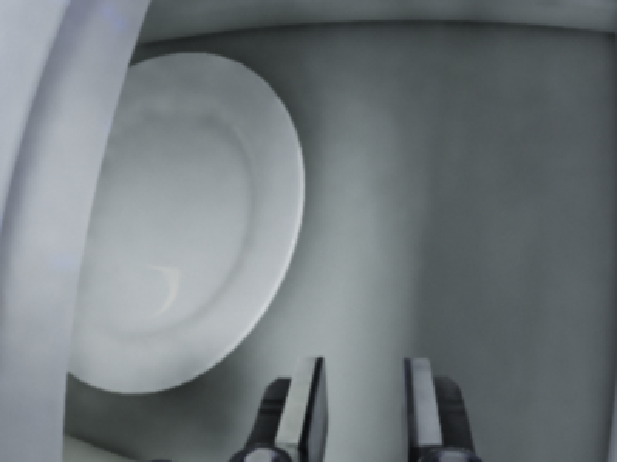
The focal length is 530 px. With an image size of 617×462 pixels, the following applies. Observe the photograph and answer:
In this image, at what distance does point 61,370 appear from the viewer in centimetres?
13.8

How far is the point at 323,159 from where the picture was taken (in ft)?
0.873

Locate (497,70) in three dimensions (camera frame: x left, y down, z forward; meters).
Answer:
(-0.093, -0.084, 0.250)

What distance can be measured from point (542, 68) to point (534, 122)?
0.106ft

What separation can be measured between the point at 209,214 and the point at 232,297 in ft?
0.168

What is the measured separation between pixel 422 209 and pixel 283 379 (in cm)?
14.1

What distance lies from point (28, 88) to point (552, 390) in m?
0.219

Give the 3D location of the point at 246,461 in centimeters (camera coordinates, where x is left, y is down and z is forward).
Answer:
(1.1, 3.9, 8.5)

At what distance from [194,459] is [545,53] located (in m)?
0.276

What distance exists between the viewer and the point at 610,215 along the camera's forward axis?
215 millimetres

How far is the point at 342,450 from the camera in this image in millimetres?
227

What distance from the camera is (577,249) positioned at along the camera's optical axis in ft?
0.711

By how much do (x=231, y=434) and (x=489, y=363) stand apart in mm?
129

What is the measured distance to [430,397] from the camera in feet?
0.345

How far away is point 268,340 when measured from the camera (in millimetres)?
251

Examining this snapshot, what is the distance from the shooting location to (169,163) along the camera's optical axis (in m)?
0.291

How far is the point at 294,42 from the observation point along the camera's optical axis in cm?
29.2

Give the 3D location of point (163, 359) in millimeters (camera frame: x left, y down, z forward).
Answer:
(72, 61, 249)
